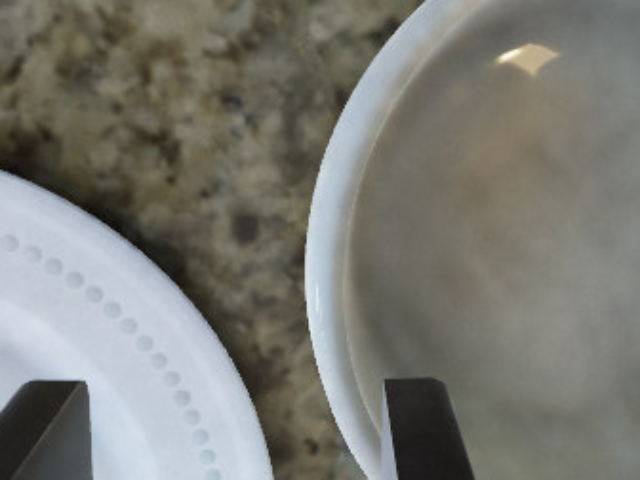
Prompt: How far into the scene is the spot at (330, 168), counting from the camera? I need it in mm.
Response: 158 mm

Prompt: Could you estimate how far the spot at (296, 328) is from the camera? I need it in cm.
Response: 22.7 cm

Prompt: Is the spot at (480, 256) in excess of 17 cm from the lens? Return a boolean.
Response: True

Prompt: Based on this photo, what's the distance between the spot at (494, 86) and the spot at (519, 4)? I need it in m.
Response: 0.022 m

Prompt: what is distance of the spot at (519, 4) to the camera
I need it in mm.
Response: 192 mm

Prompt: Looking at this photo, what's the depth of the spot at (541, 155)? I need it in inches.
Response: 8.8 in

